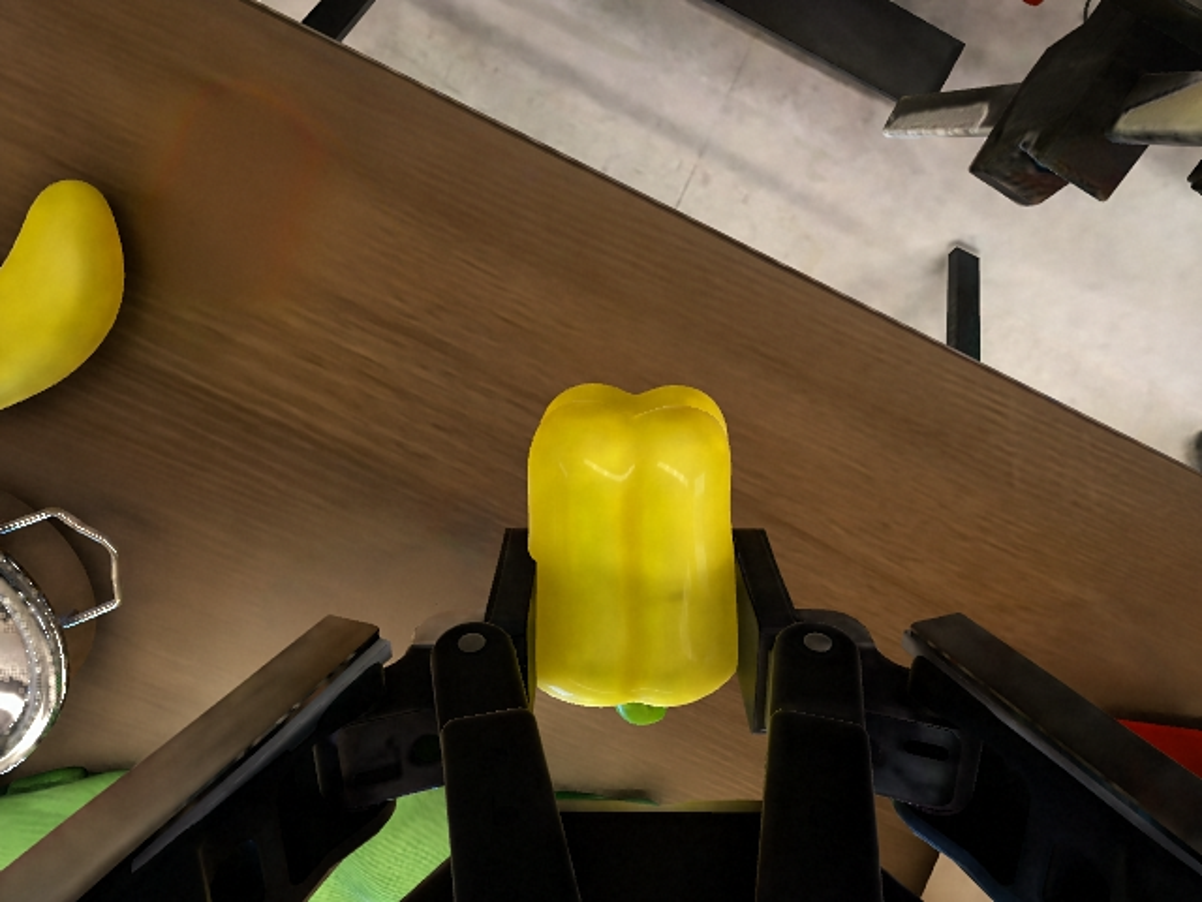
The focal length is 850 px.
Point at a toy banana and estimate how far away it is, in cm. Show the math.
Pixel: (51, 254)
Endpoints: (61, 180), (61, 379)
Size in the image = 379 - 180 = 199 px
Physical size: about 5.3 cm
Depth = focal length * physical size / size in the image = 850 * 5.3 / 199 = 22.6 cm
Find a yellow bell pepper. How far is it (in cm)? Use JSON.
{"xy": [652, 498], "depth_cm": 14.7}
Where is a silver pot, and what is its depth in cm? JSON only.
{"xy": [42, 577], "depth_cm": 25.6}
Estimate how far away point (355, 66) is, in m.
0.22
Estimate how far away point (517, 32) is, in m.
0.85
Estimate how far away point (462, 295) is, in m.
0.24
